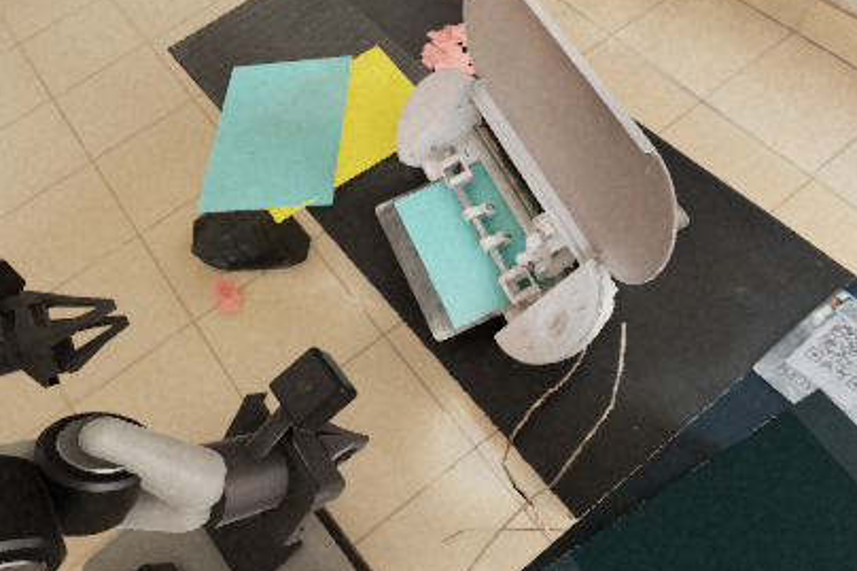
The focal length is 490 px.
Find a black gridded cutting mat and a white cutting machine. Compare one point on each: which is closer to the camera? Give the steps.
Black gridded cutting mat: at (304, 7), depth ≈ 87.8 cm
White cutting machine: at (616, 200), depth ≈ 47.3 cm
Comparison: 47.3 < 87.8
Closer to the camera: white cutting machine
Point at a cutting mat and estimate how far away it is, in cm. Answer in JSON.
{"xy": [461, 291], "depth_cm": 61.1}
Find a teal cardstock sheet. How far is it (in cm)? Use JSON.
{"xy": [270, 160], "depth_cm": 75.9}
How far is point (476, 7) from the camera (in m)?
0.586
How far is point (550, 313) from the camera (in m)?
0.534
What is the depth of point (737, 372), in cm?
57.8
